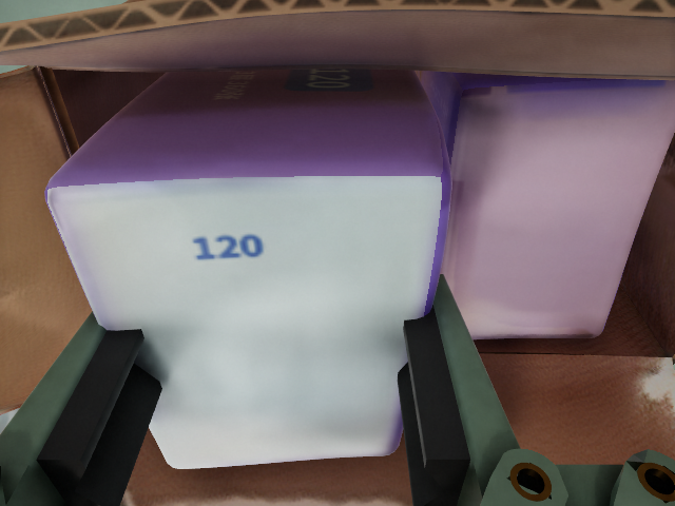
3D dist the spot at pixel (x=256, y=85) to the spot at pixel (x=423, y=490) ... 10.1 centimeters.
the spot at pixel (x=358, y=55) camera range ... 10.5 centimeters.
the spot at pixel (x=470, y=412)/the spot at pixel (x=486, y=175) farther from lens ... The spot at pixel (x=486, y=175).
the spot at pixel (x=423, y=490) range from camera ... 9.1 centimeters.
